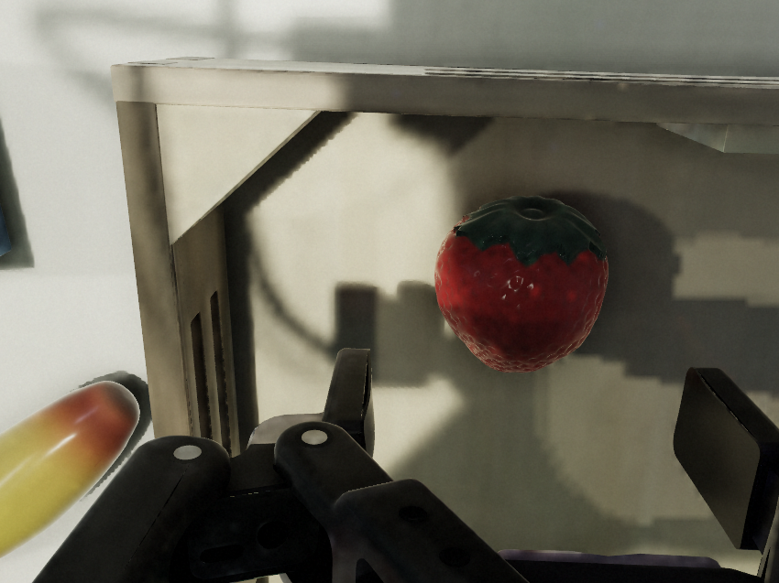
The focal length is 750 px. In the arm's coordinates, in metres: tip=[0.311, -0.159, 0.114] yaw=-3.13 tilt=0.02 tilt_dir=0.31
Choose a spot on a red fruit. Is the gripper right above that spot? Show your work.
Red fruit: at (529, 276)
Going straight down, the gripper lands at: (512, 348)
Offset right in the picture ≈ 0.002 m
Offset up in the picture ≈ 0.019 m
Picture right, in the arm's axes = (cos(yaw), sin(yaw)) = (cos(-3.13), sin(-3.13)) = (-1.000, -0.012)
Picture up, in the arm's axes = (-sin(yaw), cos(yaw)) = (0.012, -1.000)
Move = offset right × picture right + offset up × picture up = 0.002 × (-1.000, -0.012) + 0.019 × (0.012, -1.000) = (-0.002, -0.019) m
Target = tip + move = (0.311, -0.159) + (-0.002, -0.019) = (0.309, -0.178) m
Distance to move = √((-0.002)² + (-0.019)²) = 0.019 m
Lined up (within 0.02 m)? 0.019 < 0.02, so yes
